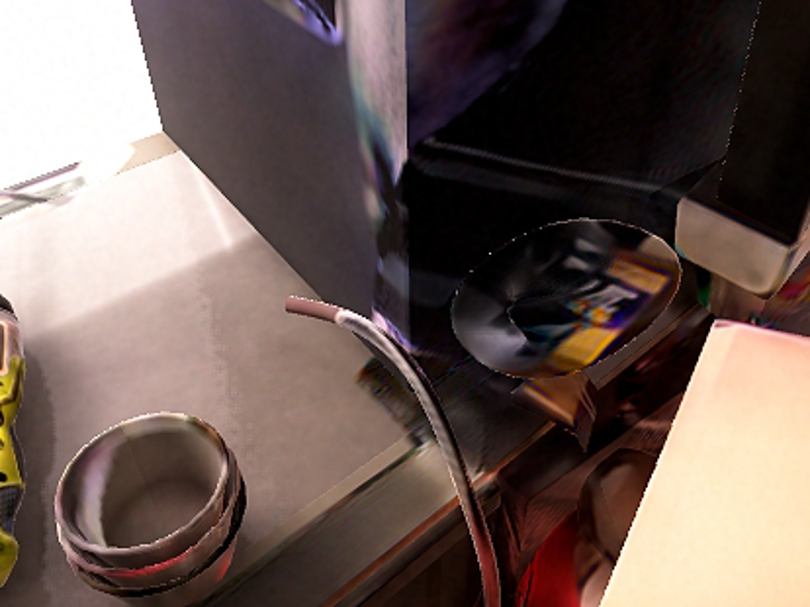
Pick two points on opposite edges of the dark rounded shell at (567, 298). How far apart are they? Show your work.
Real size ~ 9.3 cm
Opposite edges: (529, 231), (603, 360)
Apparent size = sqrt((603 - 529)**2 + (360 - 231)**2) = 149 px
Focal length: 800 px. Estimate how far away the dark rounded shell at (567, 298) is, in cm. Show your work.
Depth = focal length * real size / apparent size = 800 * 9.3 / 149 = 49.9 cm
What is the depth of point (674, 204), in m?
0.642
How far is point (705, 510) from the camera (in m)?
0.460
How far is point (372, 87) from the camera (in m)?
0.422
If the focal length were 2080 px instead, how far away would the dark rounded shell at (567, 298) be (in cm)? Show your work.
Depth = focal length * real size / apparent size = 2080 * 9.3 / 149 = 129.8 cm
